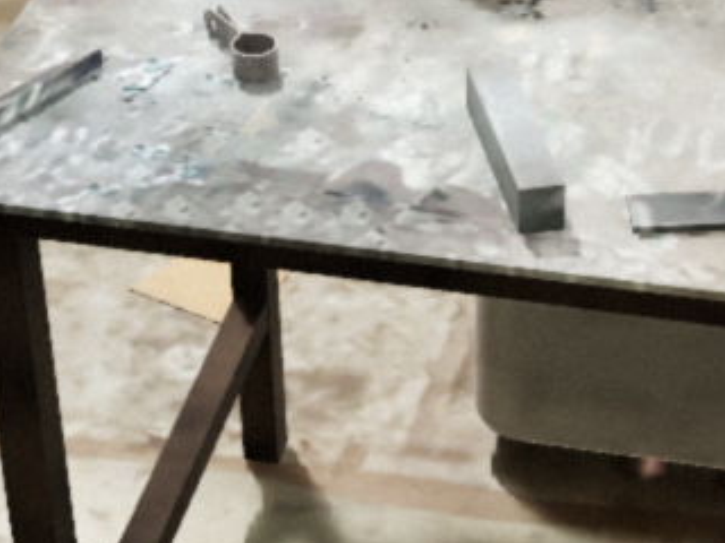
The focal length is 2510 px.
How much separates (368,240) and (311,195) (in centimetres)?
7.1

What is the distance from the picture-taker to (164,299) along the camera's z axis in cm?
302.9

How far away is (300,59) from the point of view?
197.5cm

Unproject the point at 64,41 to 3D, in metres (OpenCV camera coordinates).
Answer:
(-0.239, -0.185, 2.007)

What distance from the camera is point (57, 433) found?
202.2cm

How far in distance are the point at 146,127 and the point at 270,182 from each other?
12.3cm

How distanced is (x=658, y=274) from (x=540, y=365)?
0.908 m

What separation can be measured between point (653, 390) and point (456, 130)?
2.641ft

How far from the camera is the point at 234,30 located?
6.458 ft

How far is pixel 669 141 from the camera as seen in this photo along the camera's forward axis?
186.9 cm

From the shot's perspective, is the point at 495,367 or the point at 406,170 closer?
the point at 406,170

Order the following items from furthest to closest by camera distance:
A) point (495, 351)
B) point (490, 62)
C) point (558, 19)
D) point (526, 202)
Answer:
point (495, 351) > point (558, 19) > point (490, 62) > point (526, 202)

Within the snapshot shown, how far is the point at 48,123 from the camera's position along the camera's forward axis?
75.27 inches

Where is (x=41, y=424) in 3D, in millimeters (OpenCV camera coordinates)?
(-254, 121, 1981)

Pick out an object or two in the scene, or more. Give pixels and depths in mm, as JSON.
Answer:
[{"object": "grey metal bar", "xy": [7, 102], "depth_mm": 1906}, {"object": "grey steel block", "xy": [519, 148], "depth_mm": 1796}, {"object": "dark flat steel bar", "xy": [662, 209], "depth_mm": 1787}]

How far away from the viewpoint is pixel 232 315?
263.4 cm

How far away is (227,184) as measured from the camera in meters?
1.840

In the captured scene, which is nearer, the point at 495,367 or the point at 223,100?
the point at 223,100
